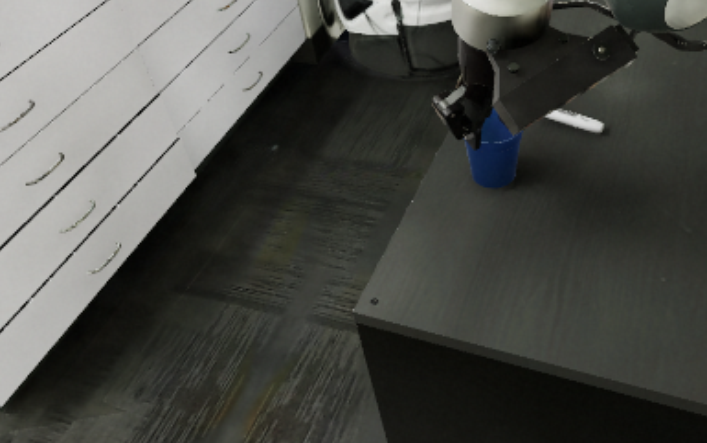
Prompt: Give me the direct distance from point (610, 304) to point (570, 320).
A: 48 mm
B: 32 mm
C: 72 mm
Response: A: 48 mm

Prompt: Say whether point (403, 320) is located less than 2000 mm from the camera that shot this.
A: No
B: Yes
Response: B: Yes

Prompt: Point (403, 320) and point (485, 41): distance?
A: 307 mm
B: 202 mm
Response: A: 307 mm

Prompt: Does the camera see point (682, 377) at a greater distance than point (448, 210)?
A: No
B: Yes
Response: A: No

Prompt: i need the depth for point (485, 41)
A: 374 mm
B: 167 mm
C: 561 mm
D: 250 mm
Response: C: 561 mm

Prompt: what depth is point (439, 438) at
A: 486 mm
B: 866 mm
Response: B: 866 mm

